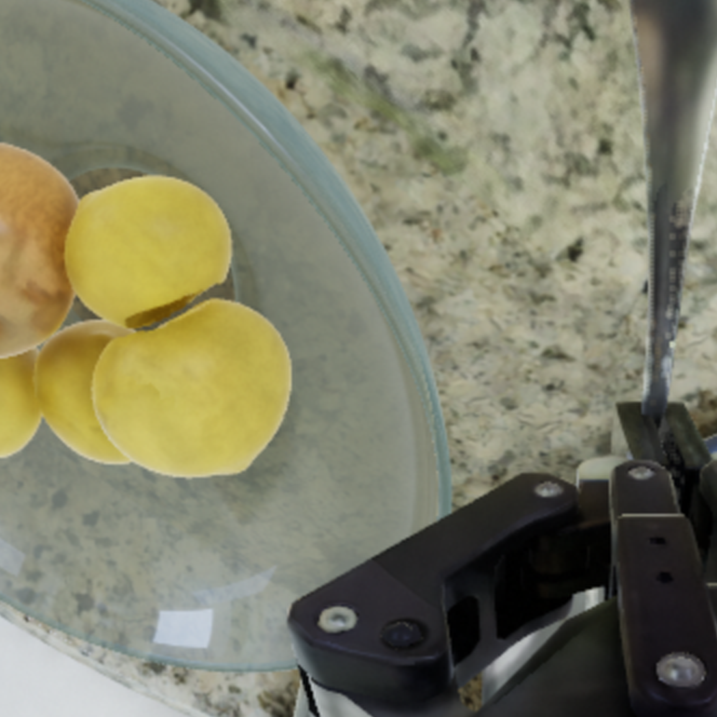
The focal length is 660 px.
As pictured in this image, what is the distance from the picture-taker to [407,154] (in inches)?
8.69

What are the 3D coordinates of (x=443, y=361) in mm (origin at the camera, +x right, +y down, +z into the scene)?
(35, 1, 273)

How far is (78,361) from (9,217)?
67 mm

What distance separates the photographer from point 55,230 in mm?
213

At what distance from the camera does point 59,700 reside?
0.307 metres

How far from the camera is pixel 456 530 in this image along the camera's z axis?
0.340 ft

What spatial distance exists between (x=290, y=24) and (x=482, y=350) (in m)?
0.146

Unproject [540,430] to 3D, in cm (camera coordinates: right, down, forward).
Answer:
(8.1, 3.3, 28.6)

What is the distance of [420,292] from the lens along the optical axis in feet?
0.835

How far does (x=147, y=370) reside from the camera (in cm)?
21.0

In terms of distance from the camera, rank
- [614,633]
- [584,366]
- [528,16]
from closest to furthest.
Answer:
[614,633]
[528,16]
[584,366]

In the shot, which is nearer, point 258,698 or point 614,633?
point 614,633

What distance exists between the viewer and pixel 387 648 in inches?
3.10

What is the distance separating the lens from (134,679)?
1.060 ft

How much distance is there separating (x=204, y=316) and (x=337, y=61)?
0.096m

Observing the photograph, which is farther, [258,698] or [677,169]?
[258,698]

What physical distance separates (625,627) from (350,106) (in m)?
0.189

